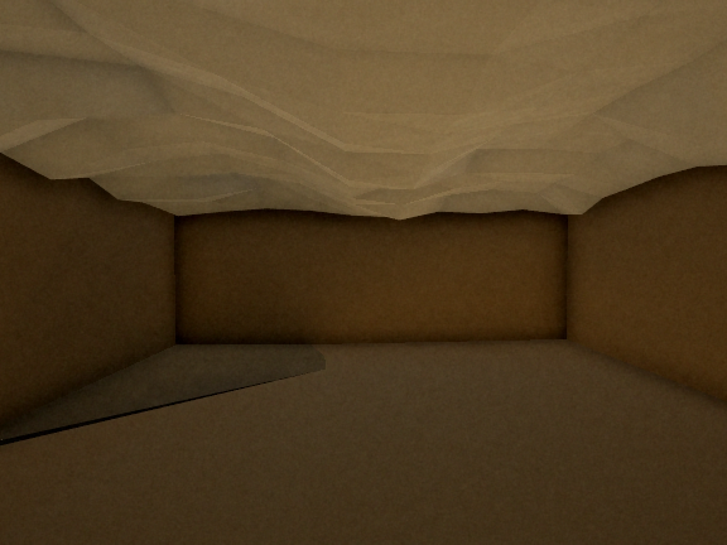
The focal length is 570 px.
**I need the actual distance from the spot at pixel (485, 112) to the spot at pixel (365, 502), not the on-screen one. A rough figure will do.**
~8 cm

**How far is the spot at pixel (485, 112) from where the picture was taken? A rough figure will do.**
~12 cm

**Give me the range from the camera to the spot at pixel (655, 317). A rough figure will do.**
~22 cm

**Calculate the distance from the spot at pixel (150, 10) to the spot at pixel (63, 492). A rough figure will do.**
~9 cm

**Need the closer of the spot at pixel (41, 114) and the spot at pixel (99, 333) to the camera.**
the spot at pixel (41, 114)

